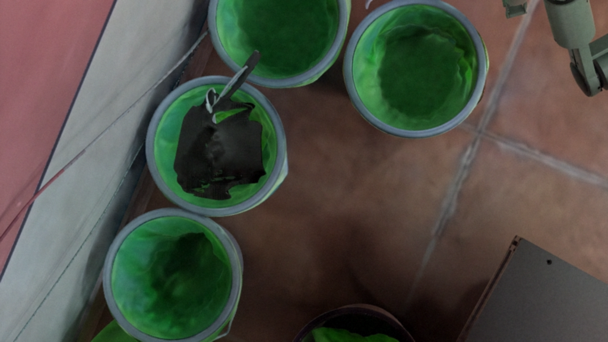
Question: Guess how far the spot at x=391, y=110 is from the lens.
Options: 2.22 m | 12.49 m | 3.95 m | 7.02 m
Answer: 2.22 m

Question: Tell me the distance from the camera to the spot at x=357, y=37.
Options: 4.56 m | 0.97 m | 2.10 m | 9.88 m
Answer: 2.10 m

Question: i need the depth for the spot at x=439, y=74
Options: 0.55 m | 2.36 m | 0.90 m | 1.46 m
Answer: 2.36 m

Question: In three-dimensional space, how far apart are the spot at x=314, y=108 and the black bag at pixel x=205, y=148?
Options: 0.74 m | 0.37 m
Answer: 0.37 m

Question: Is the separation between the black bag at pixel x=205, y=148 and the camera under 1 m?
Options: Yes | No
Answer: No

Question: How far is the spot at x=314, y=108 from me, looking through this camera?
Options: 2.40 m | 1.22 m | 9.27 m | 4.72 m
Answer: 2.40 m

